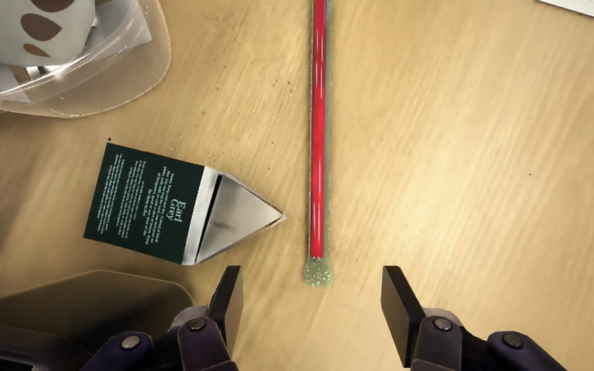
The range from the camera to the red stick at column 319, row 164 is 283 mm.
The range from the camera to point column 139, row 370 is 96 mm.
The range from the camera to the tea box at column 172, row 220 is 233 mm.
